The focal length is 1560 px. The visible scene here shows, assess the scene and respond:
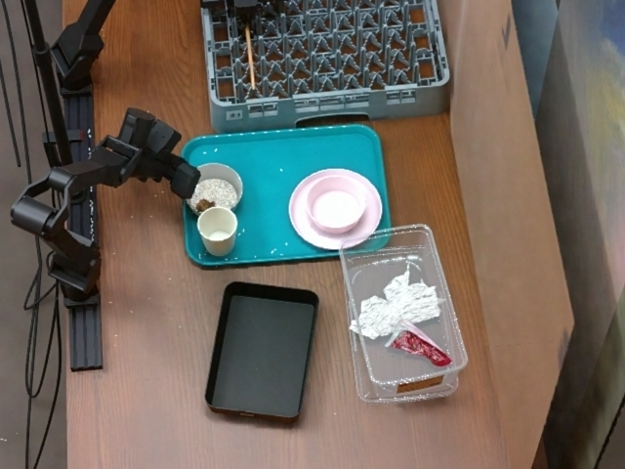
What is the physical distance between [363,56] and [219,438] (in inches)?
34.19

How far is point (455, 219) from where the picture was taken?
3128 millimetres

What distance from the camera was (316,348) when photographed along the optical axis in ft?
9.821

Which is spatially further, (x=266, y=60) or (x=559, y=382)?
(x=266, y=60)

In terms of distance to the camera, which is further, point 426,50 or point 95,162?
point 426,50

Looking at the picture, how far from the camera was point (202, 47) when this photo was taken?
3.340 m

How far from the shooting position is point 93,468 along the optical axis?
9.449 feet

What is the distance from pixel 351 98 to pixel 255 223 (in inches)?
13.82

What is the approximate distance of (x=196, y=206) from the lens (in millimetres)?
3120

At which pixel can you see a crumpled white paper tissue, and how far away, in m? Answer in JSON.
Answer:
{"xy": [420, 302], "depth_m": 3.002}

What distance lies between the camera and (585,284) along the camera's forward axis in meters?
2.446

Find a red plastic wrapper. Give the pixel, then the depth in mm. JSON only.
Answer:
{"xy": [405, 332], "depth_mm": 2976}

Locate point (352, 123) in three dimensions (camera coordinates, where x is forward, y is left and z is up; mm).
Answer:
(3242, -82, 231)

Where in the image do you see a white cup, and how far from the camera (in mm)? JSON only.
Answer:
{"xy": [216, 226], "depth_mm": 3093}

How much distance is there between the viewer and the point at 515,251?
102.12 inches

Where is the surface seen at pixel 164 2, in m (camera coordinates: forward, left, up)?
(3.400, 0.323, 0.507)

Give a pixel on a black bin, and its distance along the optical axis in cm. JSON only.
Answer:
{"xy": [270, 329], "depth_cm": 301.1}

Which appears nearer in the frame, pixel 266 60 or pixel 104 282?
pixel 104 282

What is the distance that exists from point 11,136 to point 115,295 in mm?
1211

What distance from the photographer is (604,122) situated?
221.8cm

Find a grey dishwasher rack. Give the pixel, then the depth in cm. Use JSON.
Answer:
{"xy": [409, 104], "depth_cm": 320.7}

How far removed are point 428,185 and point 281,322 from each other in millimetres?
429

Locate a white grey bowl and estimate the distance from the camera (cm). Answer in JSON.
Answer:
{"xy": [225, 172], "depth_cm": 314.6}
